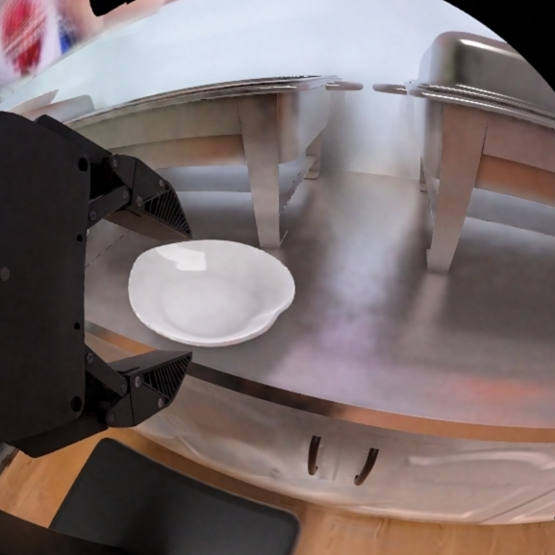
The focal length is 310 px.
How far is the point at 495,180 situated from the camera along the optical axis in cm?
23.8

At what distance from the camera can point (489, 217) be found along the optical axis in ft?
1.13

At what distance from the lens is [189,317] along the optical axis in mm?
295

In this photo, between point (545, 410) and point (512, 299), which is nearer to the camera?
point (545, 410)

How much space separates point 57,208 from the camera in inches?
2.51

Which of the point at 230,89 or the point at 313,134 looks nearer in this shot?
the point at 230,89

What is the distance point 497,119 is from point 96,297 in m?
0.48

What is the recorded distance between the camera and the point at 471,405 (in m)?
0.19

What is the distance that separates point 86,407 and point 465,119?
0.33 meters

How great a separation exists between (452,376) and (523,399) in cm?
7.2

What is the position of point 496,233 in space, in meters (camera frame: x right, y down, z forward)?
(0.340, -0.068, 0.387)

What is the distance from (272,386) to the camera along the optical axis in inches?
9.18

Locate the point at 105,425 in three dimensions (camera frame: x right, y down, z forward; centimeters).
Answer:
(-6.8, 5.8, 9.7)

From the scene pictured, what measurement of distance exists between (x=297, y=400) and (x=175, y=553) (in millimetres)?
574

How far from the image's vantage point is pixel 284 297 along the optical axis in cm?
27.5

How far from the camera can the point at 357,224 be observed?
0.42 metres

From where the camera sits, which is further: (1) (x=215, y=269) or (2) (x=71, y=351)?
(1) (x=215, y=269)
